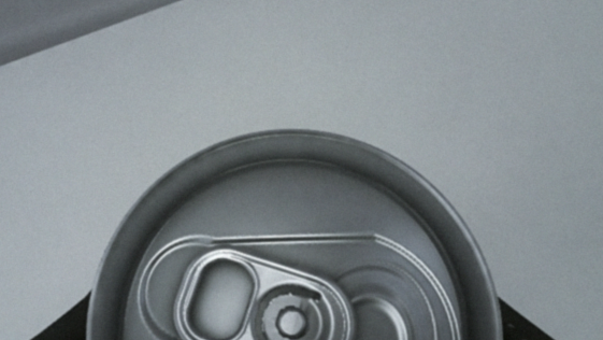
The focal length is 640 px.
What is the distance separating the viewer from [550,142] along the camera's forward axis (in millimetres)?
250

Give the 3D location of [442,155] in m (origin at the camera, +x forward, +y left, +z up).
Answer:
(0.247, -0.053, 0.005)

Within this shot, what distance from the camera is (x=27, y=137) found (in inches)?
9.51

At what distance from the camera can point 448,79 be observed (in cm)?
25.7

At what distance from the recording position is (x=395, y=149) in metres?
0.25

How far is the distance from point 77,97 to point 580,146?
196 mm

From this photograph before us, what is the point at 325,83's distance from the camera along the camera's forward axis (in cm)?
25.4

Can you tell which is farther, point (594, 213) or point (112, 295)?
point (594, 213)

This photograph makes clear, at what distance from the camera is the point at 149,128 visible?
0.24m

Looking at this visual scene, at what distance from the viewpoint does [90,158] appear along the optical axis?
24.0 centimetres

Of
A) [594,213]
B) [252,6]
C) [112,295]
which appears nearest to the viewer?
[112,295]

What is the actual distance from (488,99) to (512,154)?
0.02 metres

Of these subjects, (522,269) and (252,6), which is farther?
(252,6)

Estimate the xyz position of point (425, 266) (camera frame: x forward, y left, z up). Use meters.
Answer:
(0.089, -0.017, -0.013)

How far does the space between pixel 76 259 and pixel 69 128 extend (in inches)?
2.05

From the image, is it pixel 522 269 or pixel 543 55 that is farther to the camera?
pixel 543 55

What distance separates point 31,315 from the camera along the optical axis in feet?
0.72

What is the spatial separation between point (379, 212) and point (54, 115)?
19.0 cm

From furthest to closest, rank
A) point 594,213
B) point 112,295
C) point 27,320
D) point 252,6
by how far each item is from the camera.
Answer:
point 252,6
point 594,213
point 27,320
point 112,295

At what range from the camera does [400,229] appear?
0.09 metres

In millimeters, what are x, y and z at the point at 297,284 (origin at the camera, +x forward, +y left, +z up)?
(85, 1, -15)

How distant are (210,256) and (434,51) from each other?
0.643 feet

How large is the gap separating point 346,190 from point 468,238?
18mm
